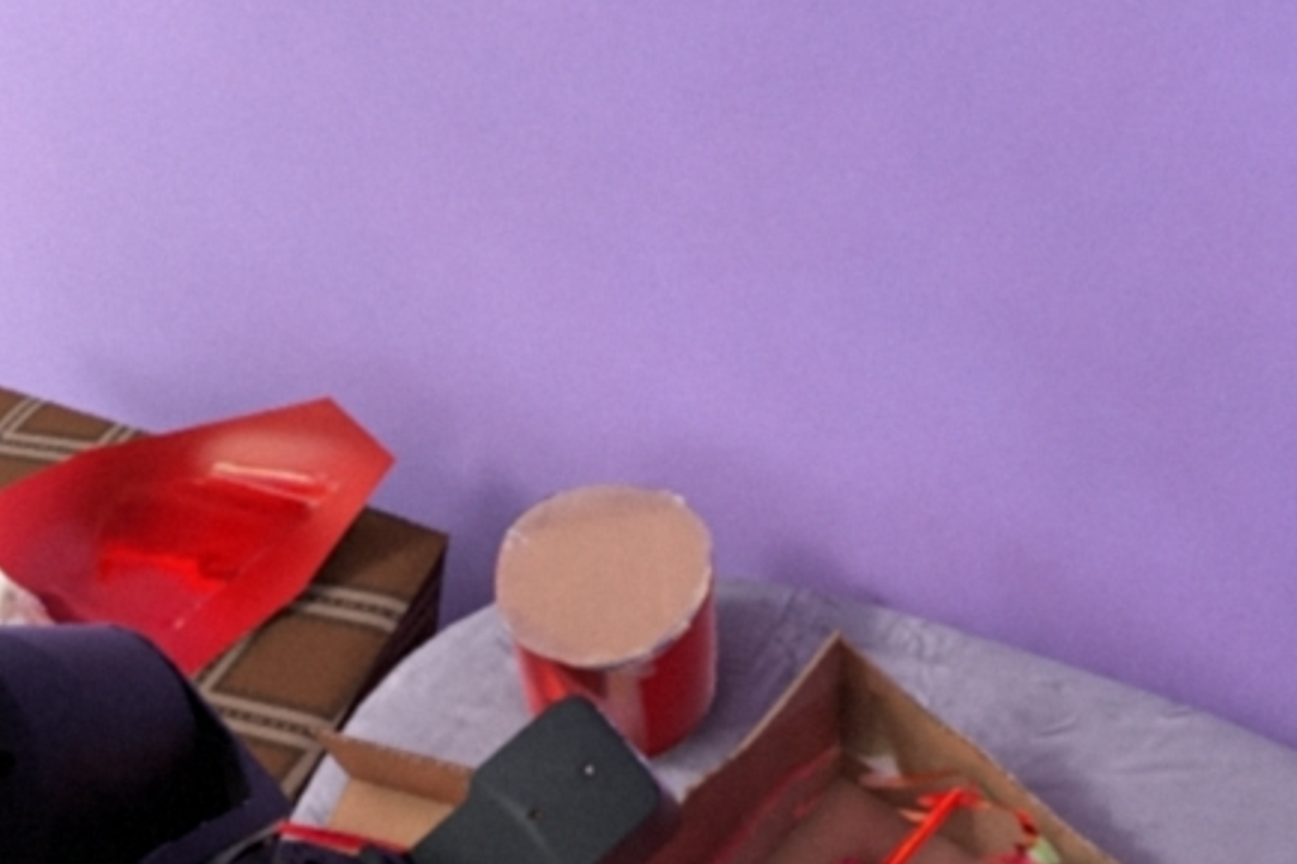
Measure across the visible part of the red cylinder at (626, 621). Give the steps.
Real size ≈ 12.4 cm
Opposite edges: (505, 621), (713, 621)
Size in pixels = 713 − 505 = 208 px
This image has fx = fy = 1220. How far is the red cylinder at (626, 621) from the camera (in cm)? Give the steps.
Depth = focal length × real size ÷ size in pixels = 1220 × 12.4 ÷ 208 = 72.7 cm
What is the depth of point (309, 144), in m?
0.779
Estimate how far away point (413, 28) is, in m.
0.659
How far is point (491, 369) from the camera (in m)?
0.878
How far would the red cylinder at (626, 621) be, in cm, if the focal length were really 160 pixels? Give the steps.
Depth = focal length × real size ÷ size in pixels = 160 × 12.4 ÷ 208 = 9.5 cm
